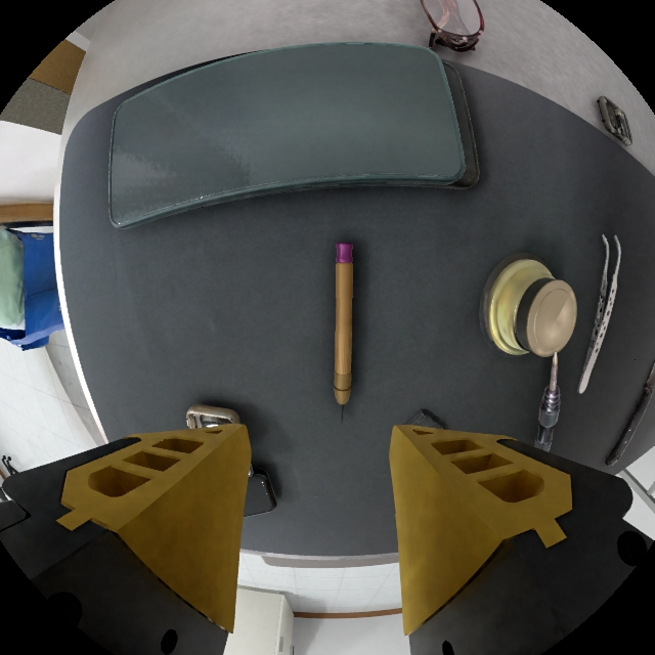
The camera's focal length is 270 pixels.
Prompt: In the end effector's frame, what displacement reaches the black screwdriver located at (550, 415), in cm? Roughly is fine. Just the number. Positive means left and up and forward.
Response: (-14, -3, 3)

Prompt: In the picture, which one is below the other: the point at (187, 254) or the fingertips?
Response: the fingertips

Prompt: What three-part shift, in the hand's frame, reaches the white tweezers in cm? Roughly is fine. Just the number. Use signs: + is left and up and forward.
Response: (-21, 4, 6)

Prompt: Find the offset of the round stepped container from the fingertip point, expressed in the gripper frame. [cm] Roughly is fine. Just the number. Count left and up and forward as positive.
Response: (-10, 3, 3)

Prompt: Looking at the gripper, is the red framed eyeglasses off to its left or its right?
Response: right

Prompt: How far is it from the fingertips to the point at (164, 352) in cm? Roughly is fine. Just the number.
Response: 11

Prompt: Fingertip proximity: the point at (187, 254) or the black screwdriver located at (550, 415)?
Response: point at (187, 254)

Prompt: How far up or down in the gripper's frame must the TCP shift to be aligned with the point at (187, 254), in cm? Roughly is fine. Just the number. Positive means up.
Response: 6

